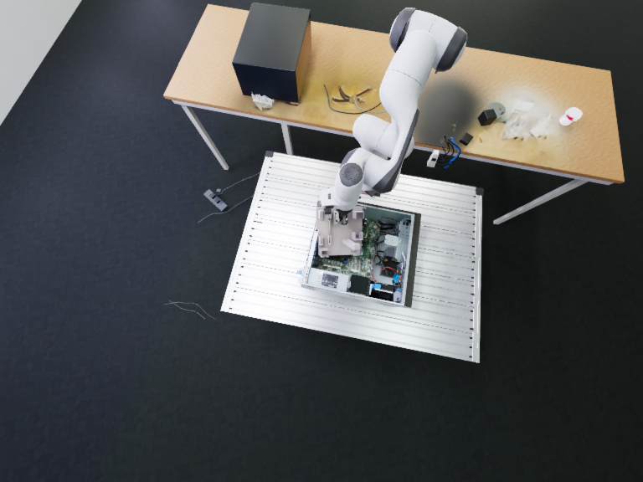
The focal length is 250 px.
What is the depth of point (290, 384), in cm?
176.0
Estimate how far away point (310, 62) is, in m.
1.51
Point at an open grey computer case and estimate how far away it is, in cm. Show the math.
Pixel: (385, 289)
Edge pixels: (352, 298), (370, 204)
Apparent span = sqrt((370 - 352)**2 + (298 - 204)**2) = 96 px
Real span ~ 42.2 cm
Depth = focal length * real span / apparent span = 250 * 42.2 / 96 = 109.9 cm
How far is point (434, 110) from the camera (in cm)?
142.5
